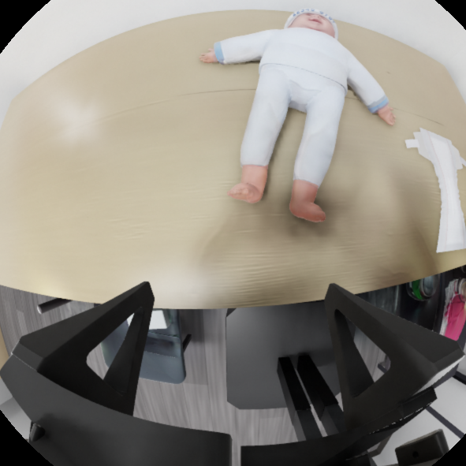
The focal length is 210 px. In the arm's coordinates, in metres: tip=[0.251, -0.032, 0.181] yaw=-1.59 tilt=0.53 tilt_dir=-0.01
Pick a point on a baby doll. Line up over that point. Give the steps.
Baby doll: pixel (306, 46)
Where the gripper would land: (240, 260)
Error right in the image ≈ 0.113 m
Error up in the image ≈ 0.378 m
Image right, in the arm's axes = (cos(yaw), sin(yaw)) = (cos(-1.59), sin(-1.59)) = (-0.019, -1.000)
Image up, in the arm's axes = (-sin(yaw), cos(yaw)) = (1.000, -0.019)
Move = error right × image right + error up × image up = 0.113 × (-0.019, -1.000) + 0.378 × (1.000, -0.019) = (0.376, -0.120) m
New position = tip + move = (0.251, -0.032) + (0.376, -0.120) = (0.627, -0.152) m
Length of the move = √(0.376² + (-0.120)²) = 0.395 m
Already lined up (within 0.02 m)? 0.395 ≥ 0.02, so no
